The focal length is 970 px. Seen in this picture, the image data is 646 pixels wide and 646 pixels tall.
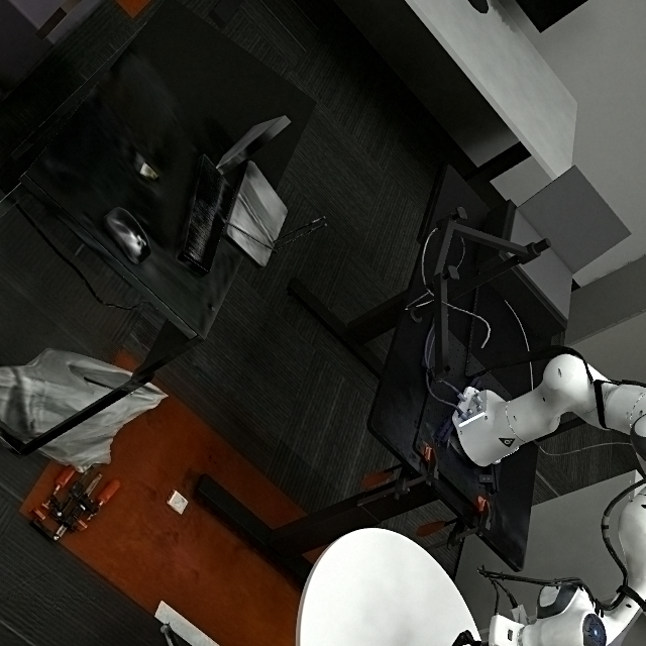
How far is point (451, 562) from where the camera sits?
350.9 cm

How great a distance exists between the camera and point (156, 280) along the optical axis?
194.2 cm

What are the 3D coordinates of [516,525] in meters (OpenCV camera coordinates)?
(0.505, 0.529, 2.527)

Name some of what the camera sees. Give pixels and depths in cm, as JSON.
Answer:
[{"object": "dark keyboard", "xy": [213, 192], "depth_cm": 214.1}, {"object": "computer mouse", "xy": [132, 242], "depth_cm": 189.0}, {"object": "grey rectangular panel", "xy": [565, 224], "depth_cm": 309.8}, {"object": "clamps", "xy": [87, 504], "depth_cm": 246.1}]

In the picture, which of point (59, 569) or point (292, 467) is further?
point (292, 467)

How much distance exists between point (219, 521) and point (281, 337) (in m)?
0.769

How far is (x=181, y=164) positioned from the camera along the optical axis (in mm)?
2150

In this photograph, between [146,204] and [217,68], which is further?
[217,68]

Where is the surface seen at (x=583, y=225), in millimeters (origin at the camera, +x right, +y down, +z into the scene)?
(836, -312, 3096)

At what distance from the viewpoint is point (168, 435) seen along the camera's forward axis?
2.789 metres

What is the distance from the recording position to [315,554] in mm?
3022

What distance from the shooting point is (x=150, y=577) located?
2.546 metres

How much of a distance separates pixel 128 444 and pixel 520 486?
107.9 centimetres

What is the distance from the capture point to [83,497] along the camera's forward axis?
8.073 feet

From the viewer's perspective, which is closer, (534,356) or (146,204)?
(146,204)

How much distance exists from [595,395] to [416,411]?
442 millimetres

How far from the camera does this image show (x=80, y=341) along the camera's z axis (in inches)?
106.32

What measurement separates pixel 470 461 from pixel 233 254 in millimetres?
836
